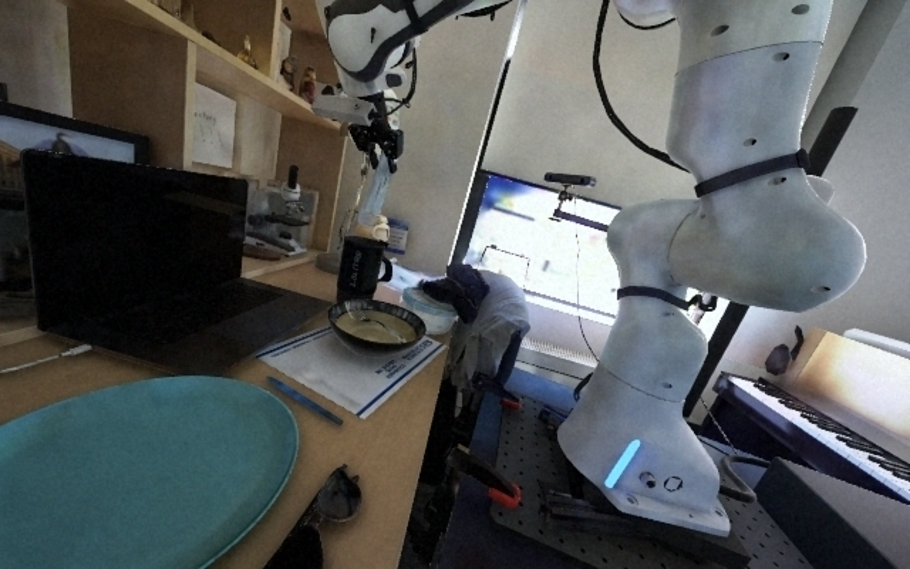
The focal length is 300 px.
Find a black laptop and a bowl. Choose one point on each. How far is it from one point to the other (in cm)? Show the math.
Black laptop: pixel (172, 288), depth ≈ 58.7 cm
Bowl: pixel (404, 319), depth ≈ 69.8 cm
Offset in the image plane ≈ 44.5 cm
Depth offset = 69.8 − 58.7 = 11.1 cm
Distance = √(offset in the image plane² + depth offset²) = √(44.5² + 11.1²) = 45.9 cm
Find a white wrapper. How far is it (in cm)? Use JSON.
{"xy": [381, 174], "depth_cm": 74.2}
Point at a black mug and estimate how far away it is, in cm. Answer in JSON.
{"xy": [366, 272], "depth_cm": 75.2}
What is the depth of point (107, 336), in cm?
43.3
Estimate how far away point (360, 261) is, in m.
0.739
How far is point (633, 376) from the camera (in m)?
0.380
